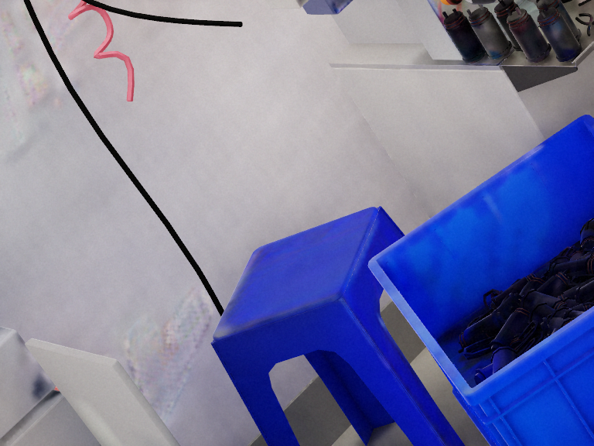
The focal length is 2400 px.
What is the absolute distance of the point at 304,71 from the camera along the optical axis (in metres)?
4.713

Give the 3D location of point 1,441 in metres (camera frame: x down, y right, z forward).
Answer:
(0.348, -0.472, 3.823)

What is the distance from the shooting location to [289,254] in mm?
4416

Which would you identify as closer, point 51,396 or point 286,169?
point 51,396

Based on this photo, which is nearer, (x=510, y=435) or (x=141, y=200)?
(x=510, y=435)

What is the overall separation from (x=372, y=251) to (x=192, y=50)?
0.568 metres

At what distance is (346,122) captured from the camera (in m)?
4.774

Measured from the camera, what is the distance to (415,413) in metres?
4.252

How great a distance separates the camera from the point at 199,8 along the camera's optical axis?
15.006 feet

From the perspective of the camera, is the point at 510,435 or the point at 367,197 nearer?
the point at 510,435

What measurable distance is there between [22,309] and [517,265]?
0.955m

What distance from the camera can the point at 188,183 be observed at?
15.036ft

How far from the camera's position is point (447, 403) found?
4.679 m

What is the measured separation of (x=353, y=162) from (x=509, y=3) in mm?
881

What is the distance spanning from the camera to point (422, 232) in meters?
3.979

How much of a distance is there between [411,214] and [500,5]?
3.134 ft

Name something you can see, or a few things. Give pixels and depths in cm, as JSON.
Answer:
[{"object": "dark cylinder", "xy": [530, 30], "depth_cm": 391.9}, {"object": "grey cylinder", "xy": [485, 33], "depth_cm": 401.6}, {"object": "blue plastic stool", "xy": [307, 279], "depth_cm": 428.8}]

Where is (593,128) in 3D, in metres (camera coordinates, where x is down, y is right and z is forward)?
(-0.154, 0.486, 3.928)
